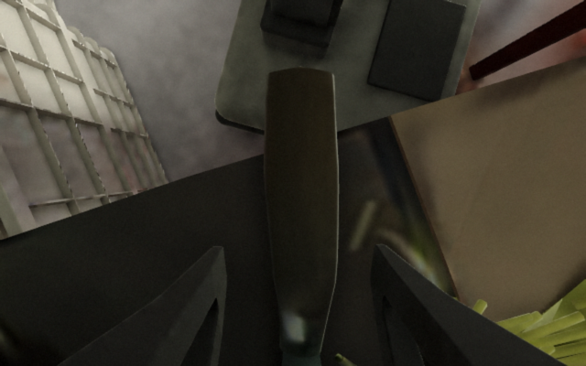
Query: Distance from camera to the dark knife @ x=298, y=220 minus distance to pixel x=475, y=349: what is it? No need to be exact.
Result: ~0.07 meters
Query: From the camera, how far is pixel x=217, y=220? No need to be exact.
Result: ~0.15 meters
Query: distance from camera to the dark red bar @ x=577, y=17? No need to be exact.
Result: ~0.62 meters
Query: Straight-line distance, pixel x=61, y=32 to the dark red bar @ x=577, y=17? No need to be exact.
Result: ~0.86 meters
